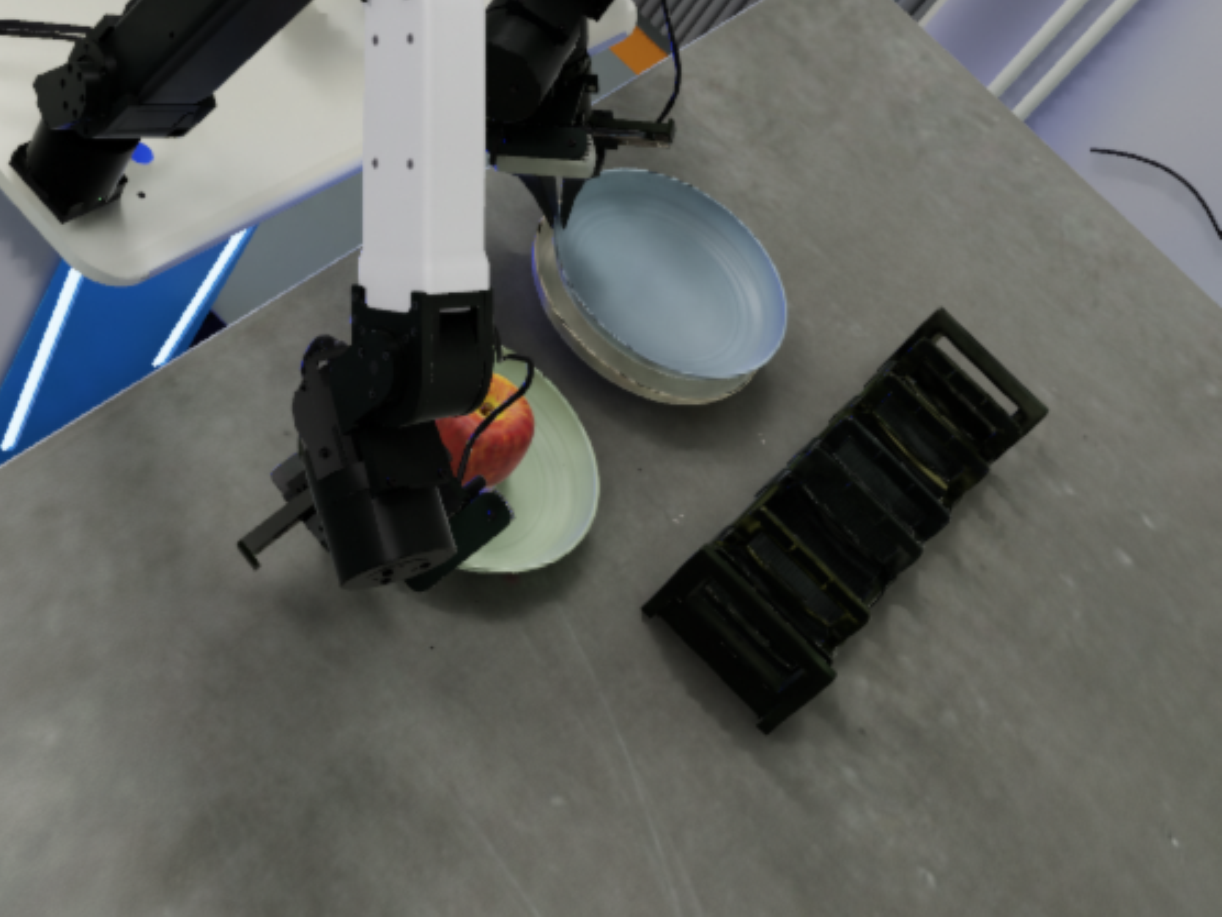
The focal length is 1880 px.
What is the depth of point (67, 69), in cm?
112.4
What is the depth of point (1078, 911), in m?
1.274
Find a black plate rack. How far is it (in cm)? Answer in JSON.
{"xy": [737, 590], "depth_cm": 119.5}
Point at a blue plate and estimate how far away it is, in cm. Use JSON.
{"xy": [636, 234], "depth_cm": 143.2}
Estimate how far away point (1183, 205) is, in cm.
252.2
